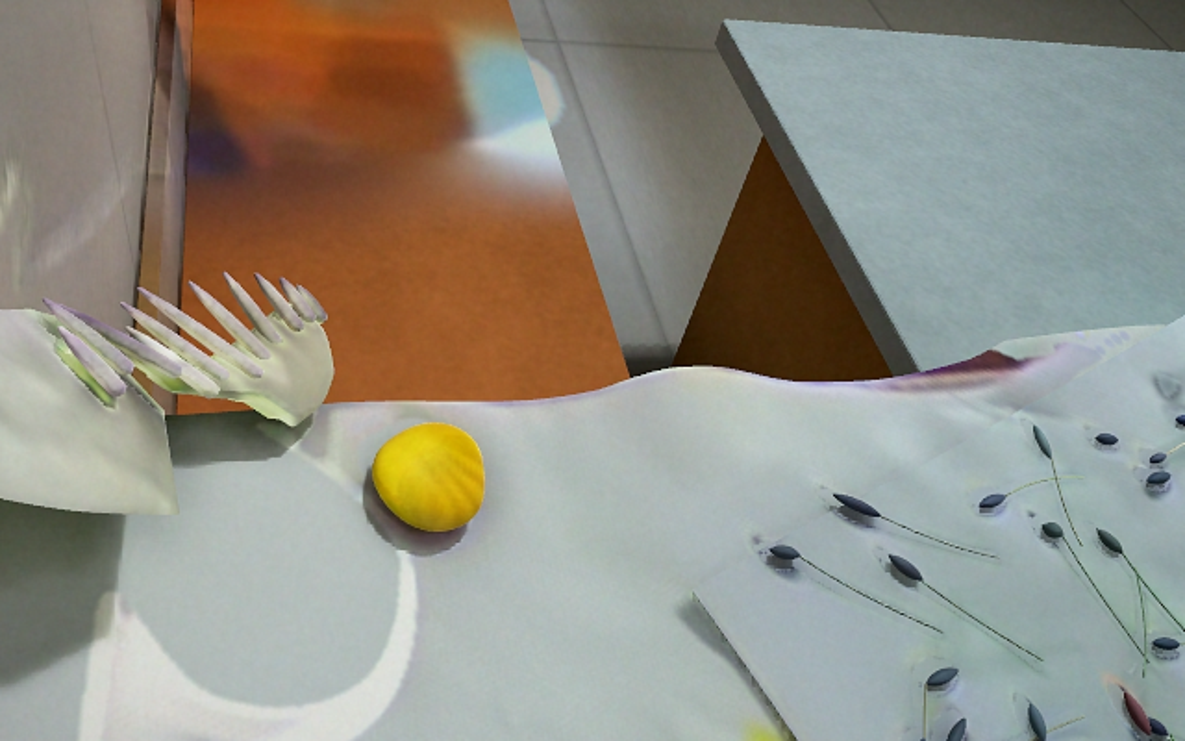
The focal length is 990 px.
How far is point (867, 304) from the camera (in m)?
0.569
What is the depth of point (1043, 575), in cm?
25.6
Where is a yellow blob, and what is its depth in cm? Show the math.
Position in the image: (449, 480)
Edges: (372, 477), (484, 477)
Apparent size = 484 − 372 = 112 px
Physical size ≈ 2.5 cm
Distance = focal length × physical size / apparent size = 990 × 2.5 / 112 = 22.1 cm
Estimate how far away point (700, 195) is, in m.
1.242
